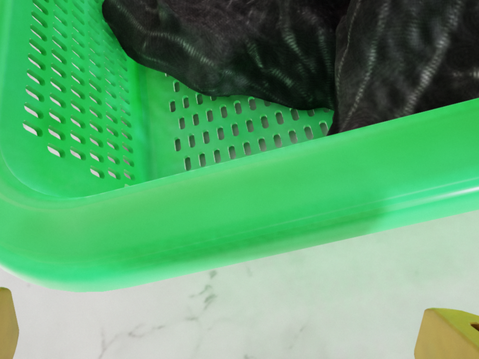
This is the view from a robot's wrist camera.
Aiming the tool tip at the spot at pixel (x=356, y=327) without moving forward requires 2 in right and 3 in down.
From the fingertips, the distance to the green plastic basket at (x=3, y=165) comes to 3 in.
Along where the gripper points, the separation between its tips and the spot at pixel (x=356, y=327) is 3 in.
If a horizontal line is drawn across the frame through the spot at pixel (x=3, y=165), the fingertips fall below it.
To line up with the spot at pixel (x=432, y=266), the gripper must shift right.
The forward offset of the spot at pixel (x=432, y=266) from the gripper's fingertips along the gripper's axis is 3 in.
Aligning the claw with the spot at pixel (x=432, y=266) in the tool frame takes 3 in right and 2 in down.
